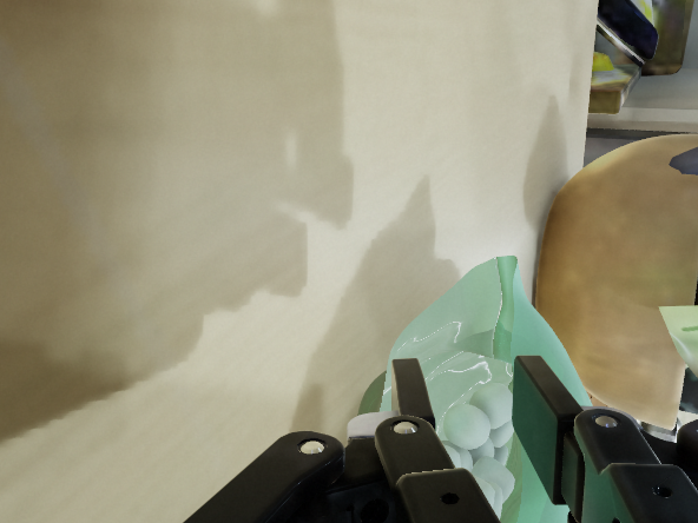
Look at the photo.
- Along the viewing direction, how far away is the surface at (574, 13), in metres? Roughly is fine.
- I'd estimate 0.55 m.
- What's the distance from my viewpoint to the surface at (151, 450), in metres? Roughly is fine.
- About 0.15 m.
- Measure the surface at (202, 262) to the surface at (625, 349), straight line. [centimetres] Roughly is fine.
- Somewhere around 41 cm.
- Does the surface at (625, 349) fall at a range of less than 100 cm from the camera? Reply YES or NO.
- YES
